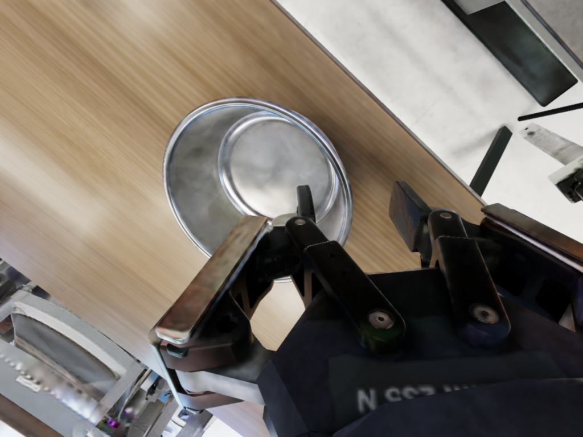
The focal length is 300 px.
From the current fingertip position, point 64,10 is reached by moving 185 mm left, 94 mm up and 102 mm forward.
Measured at the fingertips, my distance to point 109,315 is 372 mm.
Centering the claw on point 51,5 means moving it 194 mm left and 97 mm up.
From the lens, point 51,5 is about 208 mm away.
